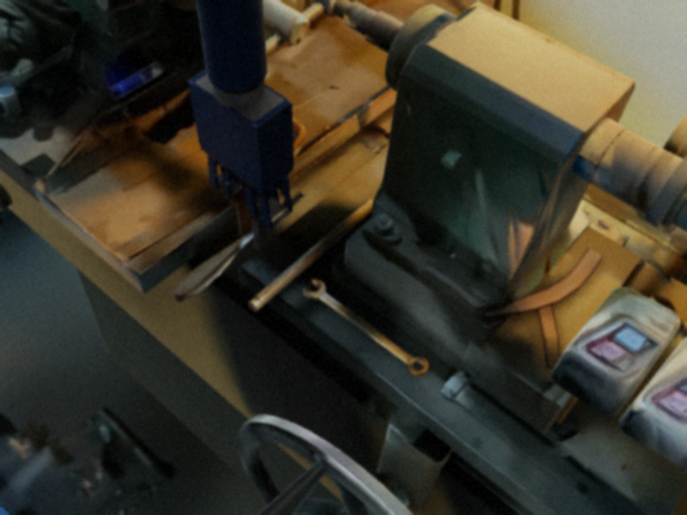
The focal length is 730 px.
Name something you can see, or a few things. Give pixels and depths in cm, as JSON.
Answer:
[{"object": "combination wrench", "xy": [392, 348], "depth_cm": 73.1}, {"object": "switch box", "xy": [604, 389], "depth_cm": 56.9}, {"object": "large spoked handwheel", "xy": [377, 494], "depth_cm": 62.2}, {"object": "long metal rod", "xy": [291, 272], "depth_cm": 77.2}]

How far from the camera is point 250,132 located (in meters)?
0.59

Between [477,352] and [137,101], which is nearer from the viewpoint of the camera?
[477,352]

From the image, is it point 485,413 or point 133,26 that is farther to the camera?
point 133,26

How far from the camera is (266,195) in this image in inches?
25.77

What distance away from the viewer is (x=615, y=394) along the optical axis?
1.852 ft

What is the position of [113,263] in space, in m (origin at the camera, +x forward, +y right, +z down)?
(0.766, -0.240, 0.006)

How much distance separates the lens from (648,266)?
648 millimetres

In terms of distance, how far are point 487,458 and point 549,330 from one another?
0.13 m

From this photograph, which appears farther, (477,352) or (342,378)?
(342,378)

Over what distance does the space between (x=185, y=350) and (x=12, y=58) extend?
17.37 inches

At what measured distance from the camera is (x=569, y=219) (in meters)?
0.76

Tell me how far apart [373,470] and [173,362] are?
2.172 ft

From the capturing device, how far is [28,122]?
34.35 inches

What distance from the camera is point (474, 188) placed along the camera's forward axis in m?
0.66

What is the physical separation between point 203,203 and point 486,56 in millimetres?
360

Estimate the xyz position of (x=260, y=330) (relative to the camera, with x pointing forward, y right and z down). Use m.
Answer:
(0.807, -0.091, 0.080)

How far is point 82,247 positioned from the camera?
3.556ft
